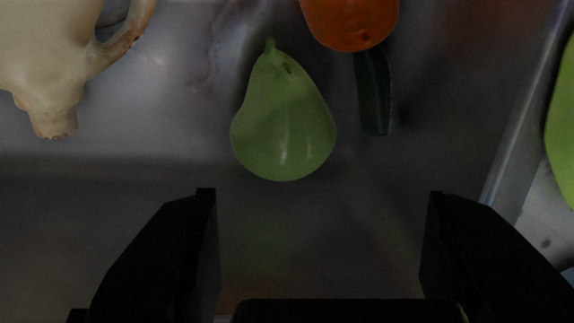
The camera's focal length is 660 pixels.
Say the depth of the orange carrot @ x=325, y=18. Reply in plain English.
192 millimeters, roughly.
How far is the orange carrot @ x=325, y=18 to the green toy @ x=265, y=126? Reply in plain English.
About 37 millimeters.
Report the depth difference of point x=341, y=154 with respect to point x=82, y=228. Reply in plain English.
Approximately 45 millimeters.
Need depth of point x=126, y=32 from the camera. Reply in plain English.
It's roughly 189 millimeters from the lens.
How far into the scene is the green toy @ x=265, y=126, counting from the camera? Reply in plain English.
202 millimeters from the camera.
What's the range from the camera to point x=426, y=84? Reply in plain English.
It's 209 millimeters away.
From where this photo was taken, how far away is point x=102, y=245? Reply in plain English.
Roughly 199 millimeters from the viewpoint.
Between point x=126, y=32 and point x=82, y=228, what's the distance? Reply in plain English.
Best guess: 61 millimeters.
